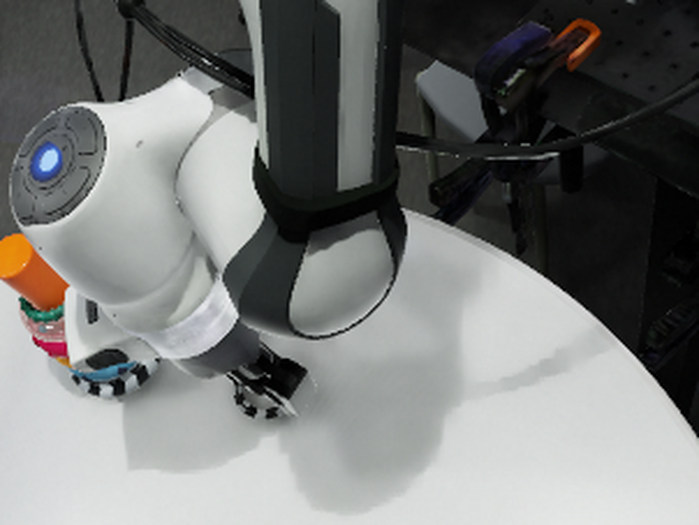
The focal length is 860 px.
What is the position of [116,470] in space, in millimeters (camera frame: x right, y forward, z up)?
(-212, 751, -190)

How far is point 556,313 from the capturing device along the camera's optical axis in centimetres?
72.9

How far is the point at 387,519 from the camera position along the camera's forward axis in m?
0.68

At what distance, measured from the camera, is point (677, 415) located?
66.8cm

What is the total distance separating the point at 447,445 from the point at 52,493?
36.5 cm

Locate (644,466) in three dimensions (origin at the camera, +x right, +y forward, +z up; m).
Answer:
(0.210, 0.654, -0.150)

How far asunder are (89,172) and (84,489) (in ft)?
1.38

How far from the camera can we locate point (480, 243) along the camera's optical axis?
0.78 meters

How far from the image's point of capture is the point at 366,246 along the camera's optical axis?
0.44 meters

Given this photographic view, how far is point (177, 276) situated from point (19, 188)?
106 mm

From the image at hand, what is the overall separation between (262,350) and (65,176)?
242mm

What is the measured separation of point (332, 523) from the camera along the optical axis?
68.2cm

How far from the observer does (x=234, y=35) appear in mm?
2533

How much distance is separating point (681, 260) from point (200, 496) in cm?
44.7

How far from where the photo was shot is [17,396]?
2.684 feet

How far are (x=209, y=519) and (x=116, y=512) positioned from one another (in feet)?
0.30

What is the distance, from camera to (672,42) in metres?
0.80

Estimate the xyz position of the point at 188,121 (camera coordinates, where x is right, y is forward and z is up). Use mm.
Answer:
(-88, 468, 76)

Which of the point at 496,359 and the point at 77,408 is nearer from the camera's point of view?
the point at 496,359

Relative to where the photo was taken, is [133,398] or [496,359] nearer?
[496,359]
